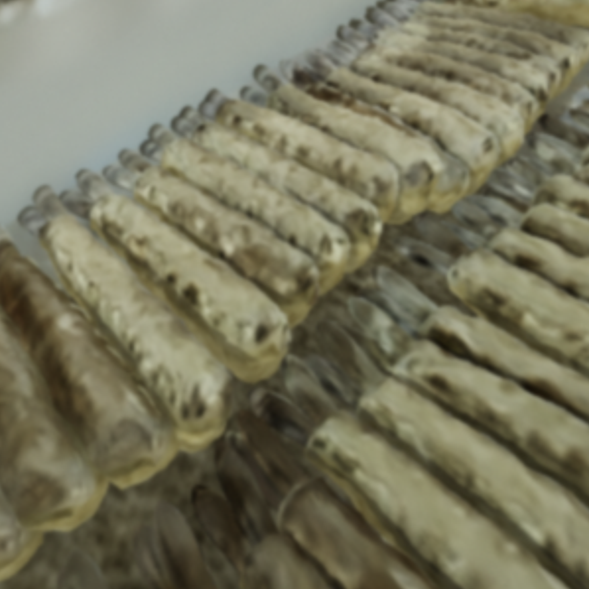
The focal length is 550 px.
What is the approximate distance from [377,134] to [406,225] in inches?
1.29

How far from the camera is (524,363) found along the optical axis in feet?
0.510

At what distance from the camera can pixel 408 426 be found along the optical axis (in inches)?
5.64

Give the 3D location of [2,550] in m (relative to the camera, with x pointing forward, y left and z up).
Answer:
(0.103, 0.055, -0.047)

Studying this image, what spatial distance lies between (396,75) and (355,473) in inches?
6.08

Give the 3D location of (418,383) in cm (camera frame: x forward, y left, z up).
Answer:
(15.4, -2.8, -2.0)

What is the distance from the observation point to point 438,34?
245mm

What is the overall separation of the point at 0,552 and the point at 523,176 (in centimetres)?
19.3

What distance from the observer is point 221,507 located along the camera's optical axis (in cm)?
12.9

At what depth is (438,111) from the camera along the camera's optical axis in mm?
199

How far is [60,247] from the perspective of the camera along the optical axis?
0.147 metres

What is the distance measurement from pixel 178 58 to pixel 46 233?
78mm

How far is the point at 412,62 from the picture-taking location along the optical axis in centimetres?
22.8

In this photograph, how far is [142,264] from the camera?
0.504ft

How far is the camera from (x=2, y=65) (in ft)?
0.404

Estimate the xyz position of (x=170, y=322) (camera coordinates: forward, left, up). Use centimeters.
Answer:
(13.3, 3.1, -0.6)

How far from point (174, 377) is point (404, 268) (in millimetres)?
91
